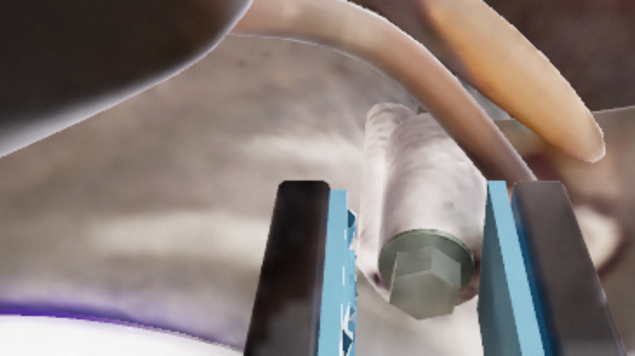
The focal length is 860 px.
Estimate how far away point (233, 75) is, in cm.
13.8
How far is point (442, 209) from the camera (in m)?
0.11
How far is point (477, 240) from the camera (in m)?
0.11
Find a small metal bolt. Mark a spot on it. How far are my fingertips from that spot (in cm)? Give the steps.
Where the fingertips would meet: at (419, 247), depth ≈ 10.5 cm
Small metal bolt: at (411, 259), depth ≈ 10.5 cm
Forward = object depth − fingertip depth = 10.5 − 10.5 = 0.0 cm
Right of the fingertips ≈ -0.1 cm
Down from the fingertips ≈ 0.1 cm
Distance = √(forward² + right² + down²) = √(0.0² + (-0.1)² + 0.1²) = 0.1 cm
